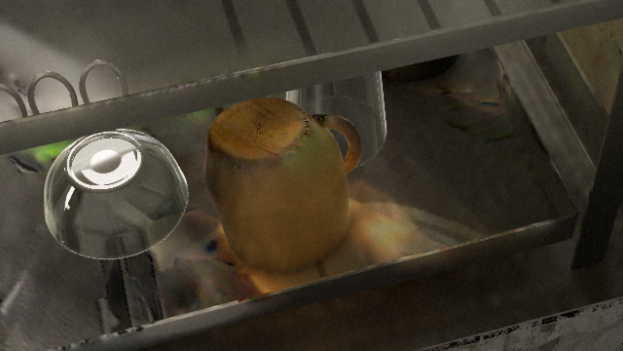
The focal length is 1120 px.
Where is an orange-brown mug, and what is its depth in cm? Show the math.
Pixel: (251, 148)
Edge pixels: (261, 269), (292, 102)
Apparent size = √((292 − 261)² + (269 − 102)²) = 170 px
Physical size ≈ 10.7 cm
Distance from the camera = focal length × physical size ÷ apparent size = 1120 × 10.7 ÷ 170 = 70.5 cm
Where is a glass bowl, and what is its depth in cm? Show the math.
Pixel: (133, 213)
Edge pixels: (44, 208), (185, 180)
Apparent size = √((185 − 44)² + (208 − 180)²) = 144 px
Physical size ≈ 9.2 cm
Distance from the camera = focal length × physical size ÷ apparent size = 1120 × 9.2 ÷ 144 = 71.6 cm
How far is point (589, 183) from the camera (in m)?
0.77
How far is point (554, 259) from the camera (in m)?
0.74
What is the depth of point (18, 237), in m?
0.73
